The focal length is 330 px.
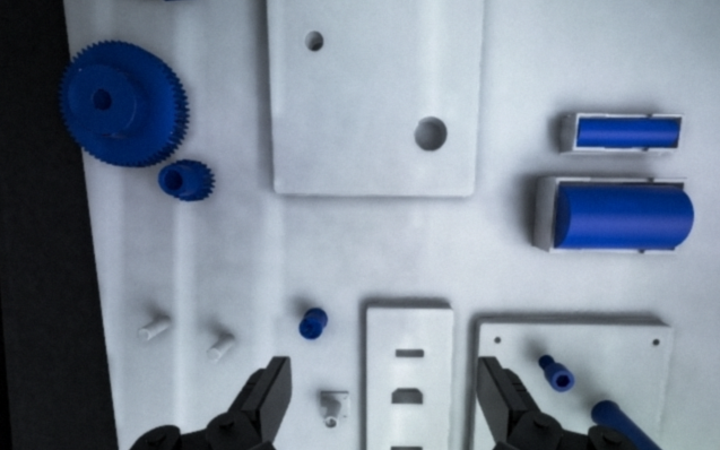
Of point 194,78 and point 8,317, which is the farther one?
point 8,317

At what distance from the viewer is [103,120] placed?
0.580 feet

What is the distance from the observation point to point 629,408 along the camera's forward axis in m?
0.182

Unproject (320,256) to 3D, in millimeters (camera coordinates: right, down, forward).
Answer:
(-22, 18, 196)

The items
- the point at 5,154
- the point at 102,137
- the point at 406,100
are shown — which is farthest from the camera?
the point at 5,154

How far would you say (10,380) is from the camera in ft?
0.758

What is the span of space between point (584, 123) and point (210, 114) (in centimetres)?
19.7

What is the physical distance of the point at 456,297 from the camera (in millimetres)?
192

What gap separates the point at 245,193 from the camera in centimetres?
19.6

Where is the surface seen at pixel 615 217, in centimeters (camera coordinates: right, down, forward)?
(12.0, -0.3, 14.7)

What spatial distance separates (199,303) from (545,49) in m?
0.241

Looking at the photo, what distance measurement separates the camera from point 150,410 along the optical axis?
21.8cm

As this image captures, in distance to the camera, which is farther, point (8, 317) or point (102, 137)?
point (8, 317)

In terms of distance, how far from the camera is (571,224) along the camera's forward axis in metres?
0.150

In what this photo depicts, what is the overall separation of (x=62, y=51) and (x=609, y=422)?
366mm

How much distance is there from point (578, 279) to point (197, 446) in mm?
198

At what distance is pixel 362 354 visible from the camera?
0.201 meters
